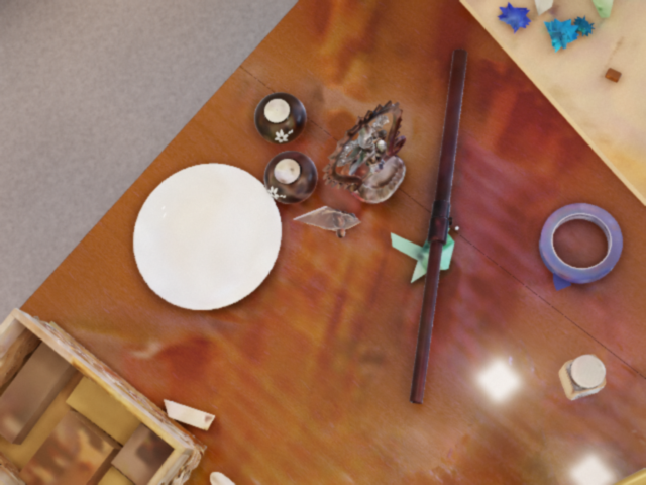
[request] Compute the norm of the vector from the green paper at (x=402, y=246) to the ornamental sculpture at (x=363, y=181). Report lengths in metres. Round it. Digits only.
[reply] 0.1
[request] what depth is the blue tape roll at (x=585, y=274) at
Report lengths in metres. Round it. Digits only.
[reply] 1.3
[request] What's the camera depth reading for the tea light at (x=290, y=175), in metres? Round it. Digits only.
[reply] 1.4
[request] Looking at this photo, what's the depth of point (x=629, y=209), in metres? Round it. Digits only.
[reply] 1.4
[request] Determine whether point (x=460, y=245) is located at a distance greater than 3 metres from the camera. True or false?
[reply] False
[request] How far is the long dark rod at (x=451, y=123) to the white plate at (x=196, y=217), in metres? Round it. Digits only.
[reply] 0.4
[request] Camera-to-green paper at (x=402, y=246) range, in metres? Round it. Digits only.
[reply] 1.4
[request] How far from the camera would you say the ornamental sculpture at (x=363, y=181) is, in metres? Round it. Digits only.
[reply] 1.4
